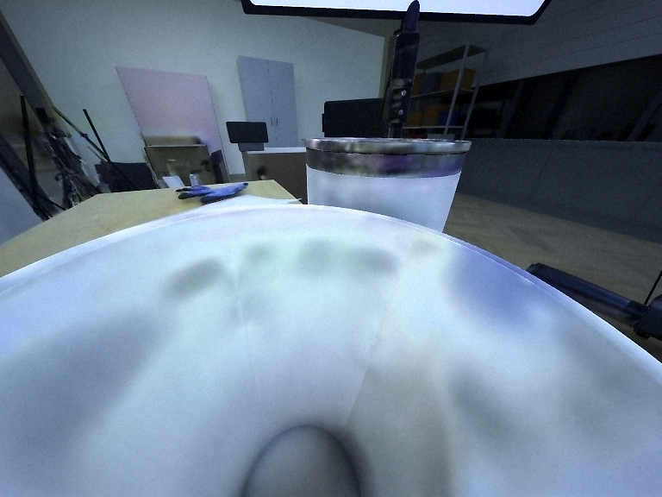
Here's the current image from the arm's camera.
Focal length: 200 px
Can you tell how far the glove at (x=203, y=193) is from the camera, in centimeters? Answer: about 53.3 centimeters
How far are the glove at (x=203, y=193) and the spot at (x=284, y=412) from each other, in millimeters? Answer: about 579 millimeters
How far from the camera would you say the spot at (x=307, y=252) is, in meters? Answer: about 0.078 meters
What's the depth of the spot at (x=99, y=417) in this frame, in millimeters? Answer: about 35 millimeters
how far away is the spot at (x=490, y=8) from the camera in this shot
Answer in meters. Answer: about 0.232 meters
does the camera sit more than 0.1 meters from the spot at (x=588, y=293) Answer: yes
